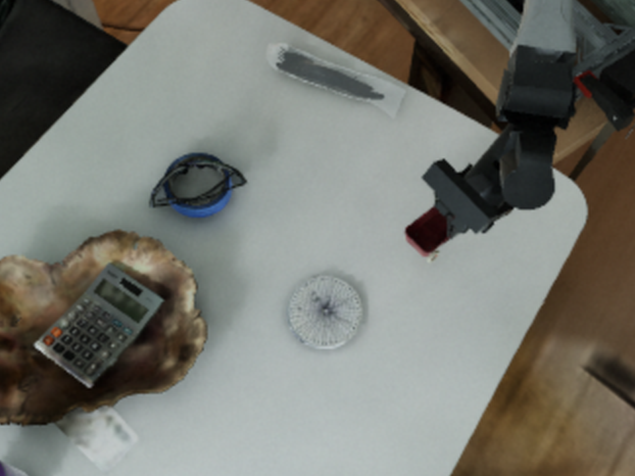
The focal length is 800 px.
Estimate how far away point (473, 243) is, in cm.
116.3
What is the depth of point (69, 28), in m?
1.53
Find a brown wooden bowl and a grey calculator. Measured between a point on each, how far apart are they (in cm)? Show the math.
Brown wooden bowl: at (8, 384), depth: about 98.4 cm
Grey calculator: at (87, 322), depth: about 103.6 cm
Offset across the image: about 10.5 cm
Depth offset = 103.6 - 98.4 = 5.2 cm
Straight-line distance = sqrt(offset across the image^2 + depth offset^2) = sqrt(10.5^2 + 5.2^2) = 11.7 cm
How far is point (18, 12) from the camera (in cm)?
154.1
